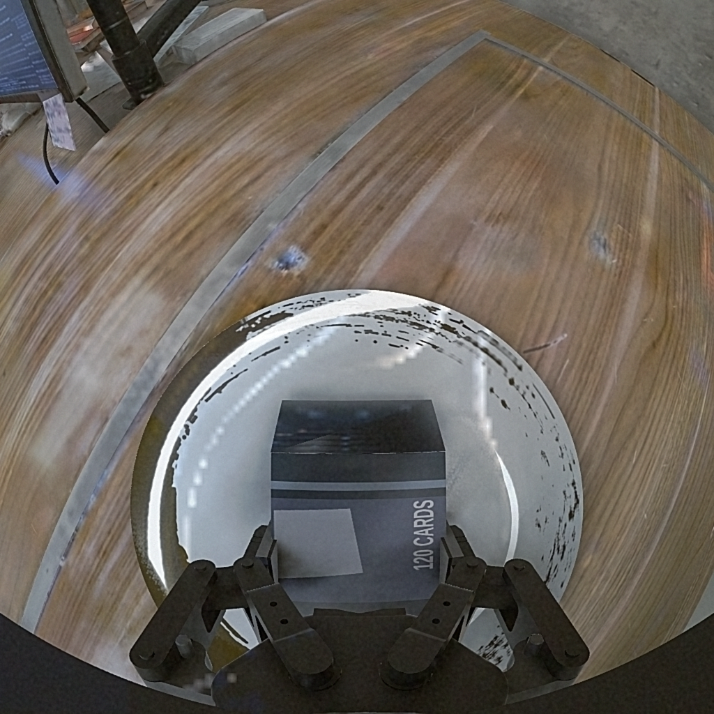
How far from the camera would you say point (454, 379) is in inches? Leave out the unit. 7.7
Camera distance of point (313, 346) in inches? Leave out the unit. 7.8
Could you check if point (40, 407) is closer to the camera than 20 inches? yes
